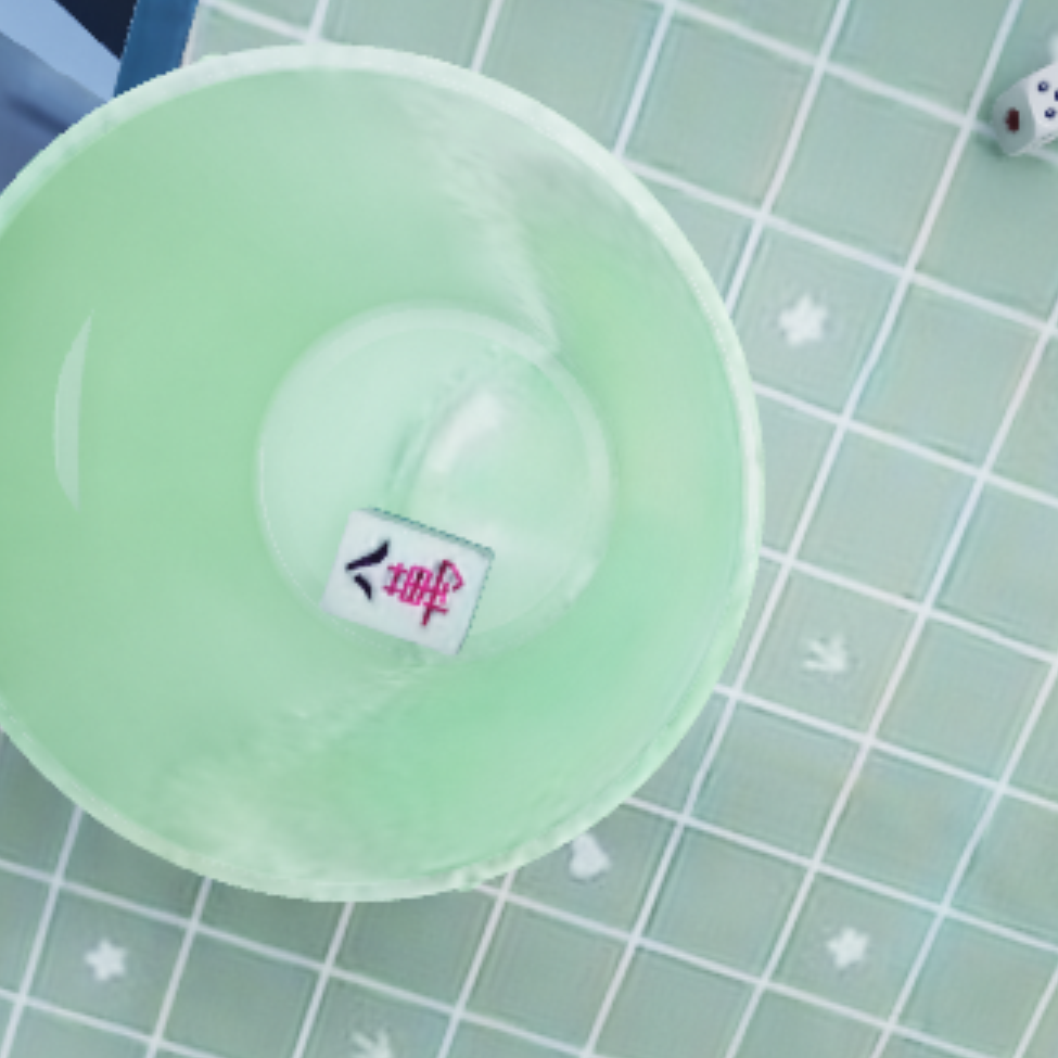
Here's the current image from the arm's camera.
How about the white mahjong tile seen at [402, 568], does it exceed 0.07 meters across? no
Guess how far the green bucket seen at [564, 402] is from the lens. Round it. Answer in a sentence. The distance between the lens and the green bucket seen at [564, 402] is 0.23 meters.
